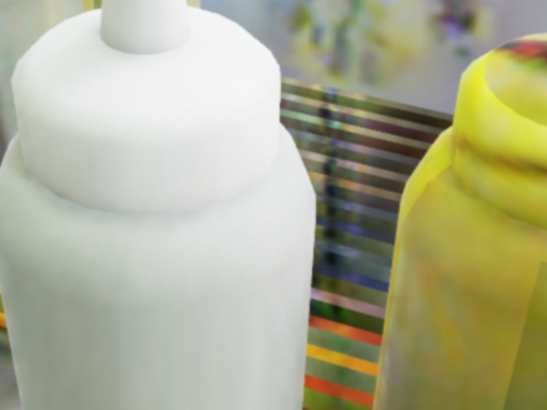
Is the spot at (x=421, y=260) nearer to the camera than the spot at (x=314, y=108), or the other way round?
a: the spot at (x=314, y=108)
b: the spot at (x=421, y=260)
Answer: b
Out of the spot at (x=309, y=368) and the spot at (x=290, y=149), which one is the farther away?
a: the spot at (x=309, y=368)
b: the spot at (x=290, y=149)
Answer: a
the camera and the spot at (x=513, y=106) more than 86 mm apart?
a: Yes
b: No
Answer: a
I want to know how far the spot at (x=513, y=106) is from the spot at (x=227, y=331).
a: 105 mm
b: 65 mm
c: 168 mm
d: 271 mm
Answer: b
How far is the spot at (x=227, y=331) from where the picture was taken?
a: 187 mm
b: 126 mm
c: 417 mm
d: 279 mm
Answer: a
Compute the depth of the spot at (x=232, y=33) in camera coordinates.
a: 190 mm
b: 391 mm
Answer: a
